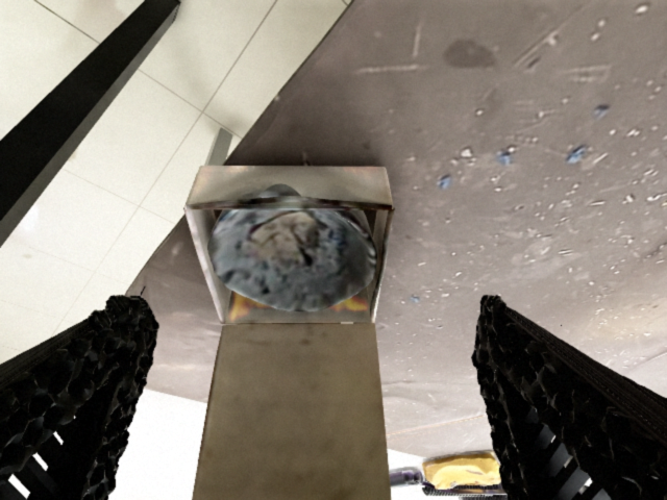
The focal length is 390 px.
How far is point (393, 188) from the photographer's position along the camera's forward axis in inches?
4.49

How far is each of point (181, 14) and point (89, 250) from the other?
848 mm

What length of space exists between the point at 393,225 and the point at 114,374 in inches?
3.42

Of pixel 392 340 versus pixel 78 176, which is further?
pixel 78 176

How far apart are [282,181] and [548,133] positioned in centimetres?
7.1

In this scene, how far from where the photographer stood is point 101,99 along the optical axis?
18.89 inches

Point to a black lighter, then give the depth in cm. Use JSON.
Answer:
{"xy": [402, 479], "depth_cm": 35.5}

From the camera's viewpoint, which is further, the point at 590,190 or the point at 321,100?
the point at 590,190

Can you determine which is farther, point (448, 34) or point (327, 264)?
point (327, 264)

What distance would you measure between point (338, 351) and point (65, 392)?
77 mm

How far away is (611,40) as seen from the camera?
8.5 centimetres

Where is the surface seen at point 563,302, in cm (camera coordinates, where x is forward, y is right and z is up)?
(16.0, 9.5, -2.2)

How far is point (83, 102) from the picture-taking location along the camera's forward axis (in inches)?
17.94

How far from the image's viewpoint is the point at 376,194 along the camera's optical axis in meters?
0.10

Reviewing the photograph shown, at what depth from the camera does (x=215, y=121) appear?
0.93 meters

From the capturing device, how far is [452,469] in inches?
12.79

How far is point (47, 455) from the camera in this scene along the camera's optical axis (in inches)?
2.86

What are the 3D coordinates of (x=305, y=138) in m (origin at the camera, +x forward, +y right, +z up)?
(0.101, -0.007, 0.029)
